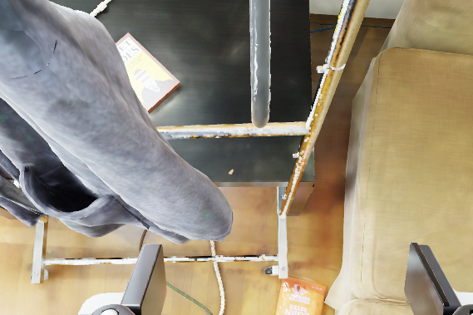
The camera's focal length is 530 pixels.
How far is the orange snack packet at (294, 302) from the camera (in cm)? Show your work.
Real size: about 13.4 cm
Edge pixels: (278, 300), (322, 308)
Size in pixels = sqrt((322 - 278)^2 + (308 - 300)^2) = 45 px
Depth = focal length * real size / size in pixels = 530 * 13.4 / 45 = 157.8 cm
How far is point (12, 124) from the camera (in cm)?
49.7
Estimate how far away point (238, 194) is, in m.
1.689
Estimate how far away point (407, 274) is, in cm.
18.8
